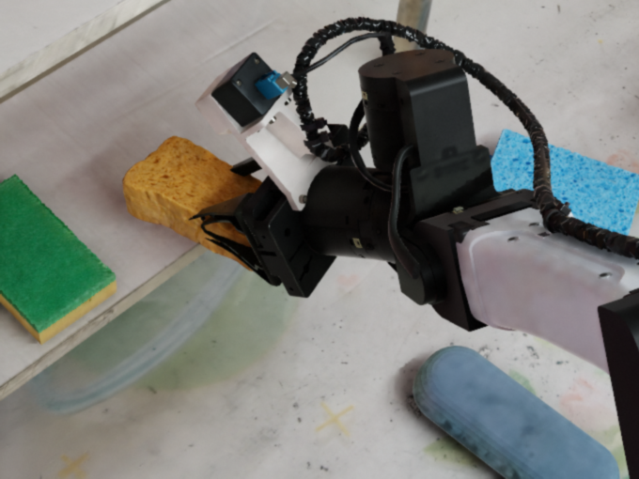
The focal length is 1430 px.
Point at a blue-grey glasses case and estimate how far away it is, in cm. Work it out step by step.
Location: (454, 378)
Edge pixels: (488, 464), (538, 397)
Span in the image = √((538 - 488)² + (464 - 397)²) = 84 px
True span ≈ 5.9 cm
Distance = focal length · true span / span in the image = 1430 · 5.9 / 84 = 100.4 cm
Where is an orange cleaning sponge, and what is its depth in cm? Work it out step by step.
Location: (200, 178)
Edge pixels: (182, 235), (218, 158)
Span in the image = √((218 - 182)² + (235 - 158)²) = 85 px
True span ≈ 5.8 cm
Distance = focal length · true span / span in the image = 1430 · 5.8 / 85 = 97.6 cm
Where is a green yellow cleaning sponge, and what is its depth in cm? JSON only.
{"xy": [30, 289], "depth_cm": 96.2}
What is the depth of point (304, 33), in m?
1.15
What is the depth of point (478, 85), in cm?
122.4
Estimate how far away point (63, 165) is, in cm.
105.4
